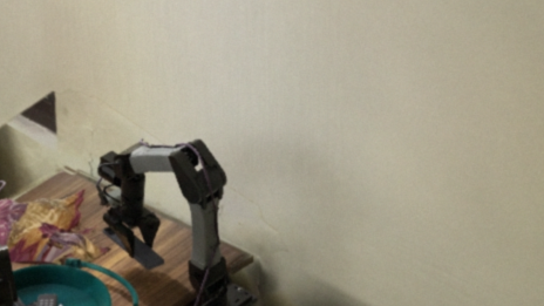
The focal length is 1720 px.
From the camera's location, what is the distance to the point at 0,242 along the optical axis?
4417mm

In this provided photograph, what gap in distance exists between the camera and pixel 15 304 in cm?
417.4

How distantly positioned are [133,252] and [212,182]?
38.7 centimetres

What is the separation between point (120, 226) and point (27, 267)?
0.28 metres

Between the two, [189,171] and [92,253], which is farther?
[92,253]

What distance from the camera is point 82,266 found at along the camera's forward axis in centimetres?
429.0

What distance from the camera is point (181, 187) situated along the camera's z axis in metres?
3.94

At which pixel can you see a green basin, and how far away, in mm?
(73, 293), 4246 mm

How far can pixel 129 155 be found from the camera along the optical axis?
4068 millimetres

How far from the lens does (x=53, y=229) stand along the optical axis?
4440 millimetres

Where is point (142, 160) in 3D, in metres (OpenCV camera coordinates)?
(-0.305, 0.017, 4.048)

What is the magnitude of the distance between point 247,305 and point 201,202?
1.223 feet

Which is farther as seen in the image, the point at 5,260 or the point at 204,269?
the point at 204,269

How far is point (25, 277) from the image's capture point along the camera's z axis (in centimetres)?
427.7

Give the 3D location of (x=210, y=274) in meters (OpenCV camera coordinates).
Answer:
(-0.146, 0.289, 4.069)

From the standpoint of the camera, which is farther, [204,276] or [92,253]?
[92,253]

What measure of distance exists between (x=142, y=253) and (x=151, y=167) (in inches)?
11.25

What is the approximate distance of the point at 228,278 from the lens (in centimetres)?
412.2
